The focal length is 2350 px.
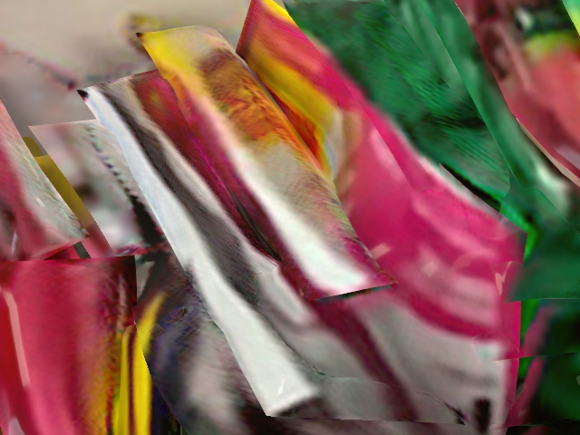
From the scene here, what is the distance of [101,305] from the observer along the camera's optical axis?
0.565 metres

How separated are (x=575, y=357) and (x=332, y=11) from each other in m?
0.118

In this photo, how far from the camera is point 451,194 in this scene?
0.562 meters

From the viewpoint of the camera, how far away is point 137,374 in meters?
0.551

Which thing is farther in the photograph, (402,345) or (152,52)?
(152,52)

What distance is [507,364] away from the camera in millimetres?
569

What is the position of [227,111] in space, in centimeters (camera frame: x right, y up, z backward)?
(-1.6, 2.7, -60.9)

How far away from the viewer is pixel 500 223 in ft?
1.815

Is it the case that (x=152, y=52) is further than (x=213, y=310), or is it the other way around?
(x=152, y=52)

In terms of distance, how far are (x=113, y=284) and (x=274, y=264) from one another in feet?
0.132

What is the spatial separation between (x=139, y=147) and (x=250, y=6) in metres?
0.059

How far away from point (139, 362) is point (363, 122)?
0.101m

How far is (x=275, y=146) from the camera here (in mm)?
597

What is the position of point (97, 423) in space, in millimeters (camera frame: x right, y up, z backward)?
(-45, -48, -542)

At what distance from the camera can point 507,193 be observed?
1.874ft

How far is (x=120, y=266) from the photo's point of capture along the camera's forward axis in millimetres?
578
